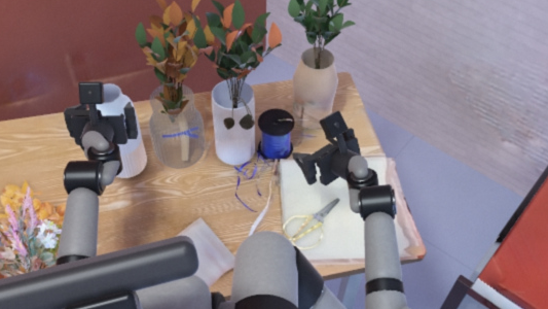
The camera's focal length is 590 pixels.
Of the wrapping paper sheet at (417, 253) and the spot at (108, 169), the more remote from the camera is the wrapping paper sheet at (417, 253).
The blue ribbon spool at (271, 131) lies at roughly 140 centimetres from the camera.
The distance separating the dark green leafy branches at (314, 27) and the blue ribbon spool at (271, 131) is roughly 26 centimetres.
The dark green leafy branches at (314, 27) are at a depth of 135 centimetres.
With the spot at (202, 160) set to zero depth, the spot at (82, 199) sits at -45 centimetres.
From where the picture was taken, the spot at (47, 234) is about 125 centimetres away.
